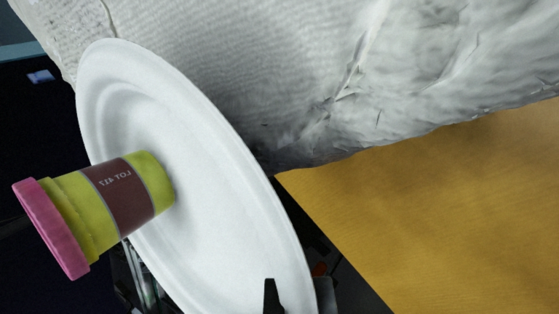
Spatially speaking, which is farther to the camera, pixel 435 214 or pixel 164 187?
pixel 435 214

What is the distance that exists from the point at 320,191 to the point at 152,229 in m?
0.216

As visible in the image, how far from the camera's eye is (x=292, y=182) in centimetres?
38.1

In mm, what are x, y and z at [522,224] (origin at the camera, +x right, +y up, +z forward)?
(207, -57, 239)

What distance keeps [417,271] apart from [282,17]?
0.330 m

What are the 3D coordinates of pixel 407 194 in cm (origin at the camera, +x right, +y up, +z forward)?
(13.2, -3.9, 28.9)

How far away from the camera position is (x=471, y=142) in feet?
0.764

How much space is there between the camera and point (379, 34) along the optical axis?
8.6cm

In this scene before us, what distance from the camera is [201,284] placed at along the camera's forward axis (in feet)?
0.597

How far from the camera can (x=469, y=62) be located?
2.85 inches

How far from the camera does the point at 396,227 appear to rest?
0.316 meters

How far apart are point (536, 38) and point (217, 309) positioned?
7.25 inches

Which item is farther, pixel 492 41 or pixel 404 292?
pixel 404 292

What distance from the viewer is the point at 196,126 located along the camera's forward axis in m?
0.082

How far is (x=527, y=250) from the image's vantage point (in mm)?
247

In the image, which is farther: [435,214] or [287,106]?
[435,214]

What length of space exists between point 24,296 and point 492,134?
5.554 feet
